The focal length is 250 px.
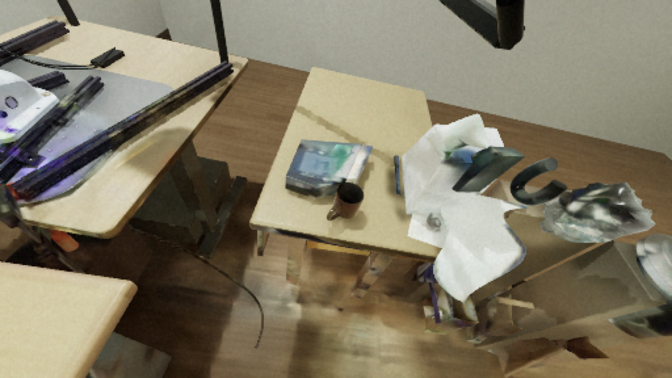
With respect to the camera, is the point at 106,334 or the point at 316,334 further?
the point at 316,334

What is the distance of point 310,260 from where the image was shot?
1.296 m

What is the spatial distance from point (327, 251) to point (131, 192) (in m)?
0.964

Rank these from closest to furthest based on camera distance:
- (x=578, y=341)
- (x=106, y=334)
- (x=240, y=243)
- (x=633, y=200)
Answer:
(x=106, y=334), (x=633, y=200), (x=578, y=341), (x=240, y=243)

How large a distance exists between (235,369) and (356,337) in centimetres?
49.5

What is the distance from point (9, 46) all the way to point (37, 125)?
0.380 meters

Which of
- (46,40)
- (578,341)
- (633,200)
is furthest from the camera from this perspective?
(578,341)

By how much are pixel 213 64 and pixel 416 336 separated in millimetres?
1389

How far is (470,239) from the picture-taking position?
57.8 centimetres

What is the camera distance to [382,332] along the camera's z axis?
113.8 cm

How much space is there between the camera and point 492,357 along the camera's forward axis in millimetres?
1151

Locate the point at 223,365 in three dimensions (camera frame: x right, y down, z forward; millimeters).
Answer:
(-430, 676, 968)

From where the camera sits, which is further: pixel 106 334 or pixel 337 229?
pixel 337 229

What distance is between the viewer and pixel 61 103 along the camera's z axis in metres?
0.586

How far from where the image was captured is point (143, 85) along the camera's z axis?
0.723m

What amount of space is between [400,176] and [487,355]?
40.57 inches

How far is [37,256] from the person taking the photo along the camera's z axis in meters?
0.788

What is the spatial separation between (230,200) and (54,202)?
851 millimetres

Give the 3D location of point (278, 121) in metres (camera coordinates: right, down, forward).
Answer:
(-0.446, -0.528, 1.974)

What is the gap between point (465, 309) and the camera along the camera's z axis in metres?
1.058

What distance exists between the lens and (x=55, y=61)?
72.6 cm

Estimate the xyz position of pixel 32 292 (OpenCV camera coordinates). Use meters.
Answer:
(-0.461, 0.156, 0.384)

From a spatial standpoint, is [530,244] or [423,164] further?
[530,244]
